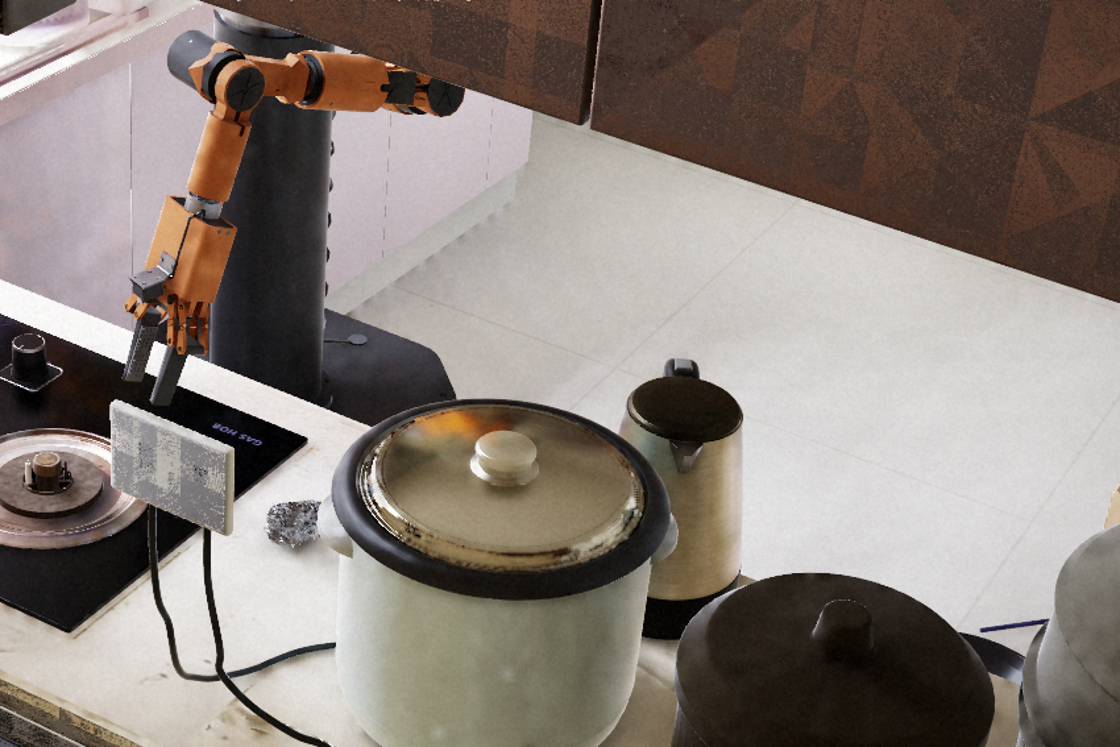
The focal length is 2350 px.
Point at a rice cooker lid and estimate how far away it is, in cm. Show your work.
Location: (530, 461)
Edges: (360, 489), (642, 489)
Apparent size = 642 − 360 = 282 px
Physical size ≈ 25.3 cm
Distance from the camera = focal length × physical size / apparent size = 2350 × 25.3 / 282 = 210.8 cm
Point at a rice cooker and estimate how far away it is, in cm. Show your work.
Location: (456, 704)
Edges: (320, 536), (641, 633)
Apparent size = √((641 − 320)² + (633 − 536)²) = 335 px
Physical size ≈ 30.2 cm
Distance from the camera = focal length × physical size / apparent size = 2350 × 30.2 / 335 = 211.9 cm
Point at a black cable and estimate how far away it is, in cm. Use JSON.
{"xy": [170, 626], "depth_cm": 206.5}
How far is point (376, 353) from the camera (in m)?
3.454
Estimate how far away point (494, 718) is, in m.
2.075
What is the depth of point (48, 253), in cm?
344.5
